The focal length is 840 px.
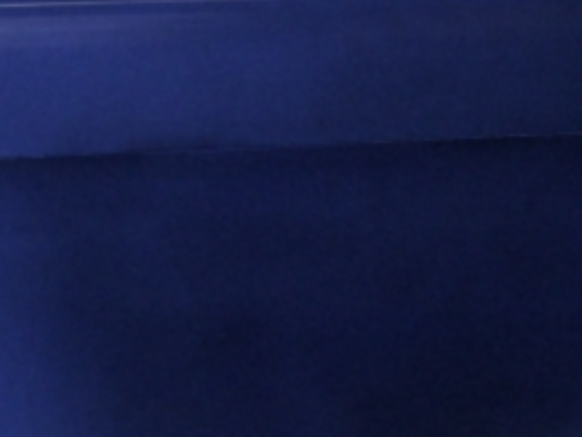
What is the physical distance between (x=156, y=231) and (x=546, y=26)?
1.64 inches

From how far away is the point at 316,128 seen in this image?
6.1 centimetres

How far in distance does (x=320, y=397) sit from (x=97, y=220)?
0.123 feet

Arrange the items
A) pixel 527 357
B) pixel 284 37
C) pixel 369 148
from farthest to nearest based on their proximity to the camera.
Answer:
pixel 527 357 > pixel 369 148 > pixel 284 37

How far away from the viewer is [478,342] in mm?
98

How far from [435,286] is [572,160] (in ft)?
0.065

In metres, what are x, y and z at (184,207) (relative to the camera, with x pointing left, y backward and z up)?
(0.010, -0.081, 0.001)

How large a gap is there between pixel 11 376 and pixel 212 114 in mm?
49

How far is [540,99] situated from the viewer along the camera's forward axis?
0.203ft

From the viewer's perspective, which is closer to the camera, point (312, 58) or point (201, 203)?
point (312, 58)

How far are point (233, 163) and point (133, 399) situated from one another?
0.036 meters

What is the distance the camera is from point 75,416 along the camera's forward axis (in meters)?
0.099

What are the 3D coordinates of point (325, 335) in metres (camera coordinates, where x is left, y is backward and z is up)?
(-0.004, -0.095, -0.013)

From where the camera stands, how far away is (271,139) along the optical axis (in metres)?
0.061

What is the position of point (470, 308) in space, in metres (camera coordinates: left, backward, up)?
(-0.020, -0.094, -0.010)

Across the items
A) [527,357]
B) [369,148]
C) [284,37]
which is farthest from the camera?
[527,357]

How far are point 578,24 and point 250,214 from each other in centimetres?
3.6

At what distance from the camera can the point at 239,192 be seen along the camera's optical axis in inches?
3.16

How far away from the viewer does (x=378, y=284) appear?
0.090 metres

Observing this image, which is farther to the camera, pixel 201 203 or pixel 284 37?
pixel 201 203

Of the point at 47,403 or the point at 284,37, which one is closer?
the point at 284,37

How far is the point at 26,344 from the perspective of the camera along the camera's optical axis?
0.090 meters

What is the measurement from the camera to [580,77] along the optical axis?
6.1cm
